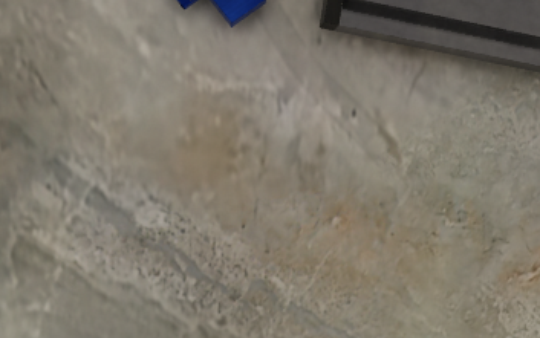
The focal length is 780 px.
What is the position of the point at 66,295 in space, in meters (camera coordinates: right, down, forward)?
(-0.095, 0.059, 0.369)

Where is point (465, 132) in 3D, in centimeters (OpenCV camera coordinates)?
(10.1, -1.9, 40.4)

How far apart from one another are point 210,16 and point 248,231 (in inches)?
4.30

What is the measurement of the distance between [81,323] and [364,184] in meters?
0.152

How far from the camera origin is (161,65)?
1.255 feet

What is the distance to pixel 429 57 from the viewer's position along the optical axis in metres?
0.404

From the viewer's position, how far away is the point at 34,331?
0.366 m

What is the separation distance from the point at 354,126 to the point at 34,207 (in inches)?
6.34

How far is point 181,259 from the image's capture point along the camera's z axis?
37.8cm

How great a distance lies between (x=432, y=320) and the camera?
394 millimetres

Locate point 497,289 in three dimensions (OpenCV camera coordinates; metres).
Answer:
(0.115, 0.060, 0.400)

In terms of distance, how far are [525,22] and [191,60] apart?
0.173 meters

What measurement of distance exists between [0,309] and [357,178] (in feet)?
0.594

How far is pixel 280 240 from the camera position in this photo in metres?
0.386

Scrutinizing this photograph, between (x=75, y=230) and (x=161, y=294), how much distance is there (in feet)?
0.167

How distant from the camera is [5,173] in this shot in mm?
368

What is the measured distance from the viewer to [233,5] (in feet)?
1.248

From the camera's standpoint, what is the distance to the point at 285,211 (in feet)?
1.269
